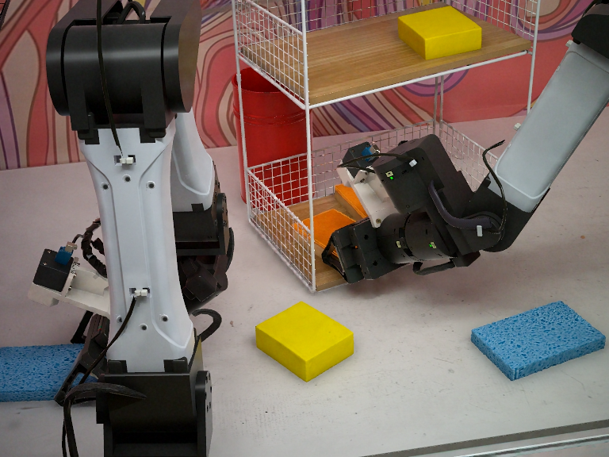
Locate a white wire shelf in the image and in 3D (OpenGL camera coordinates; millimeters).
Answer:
(356, 48), at (61, 211, -1092)

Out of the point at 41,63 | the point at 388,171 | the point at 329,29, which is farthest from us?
the point at 41,63

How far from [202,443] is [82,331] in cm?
32.2

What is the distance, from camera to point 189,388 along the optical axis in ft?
2.34

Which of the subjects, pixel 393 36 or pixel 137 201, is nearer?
pixel 137 201

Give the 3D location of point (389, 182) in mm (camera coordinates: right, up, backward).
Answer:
(87, 47, -954)

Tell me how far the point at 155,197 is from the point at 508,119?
952mm

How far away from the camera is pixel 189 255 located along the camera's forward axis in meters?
0.90

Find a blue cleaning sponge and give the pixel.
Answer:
(544, 348)

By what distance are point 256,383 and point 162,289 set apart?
29.8 cm

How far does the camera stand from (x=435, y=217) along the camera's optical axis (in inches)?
37.45

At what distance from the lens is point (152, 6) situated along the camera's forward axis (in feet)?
4.50

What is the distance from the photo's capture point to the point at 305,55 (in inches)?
37.19

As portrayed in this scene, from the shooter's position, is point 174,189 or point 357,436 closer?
point 174,189

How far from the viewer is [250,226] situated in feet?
4.06

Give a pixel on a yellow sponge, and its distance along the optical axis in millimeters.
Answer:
(447,22), 1068 millimeters

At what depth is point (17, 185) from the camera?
136.2 centimetres

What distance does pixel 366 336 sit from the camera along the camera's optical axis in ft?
3.36

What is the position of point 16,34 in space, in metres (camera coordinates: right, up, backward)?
(-0.421, 0.283, -1.357)

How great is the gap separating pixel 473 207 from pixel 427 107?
0.64m
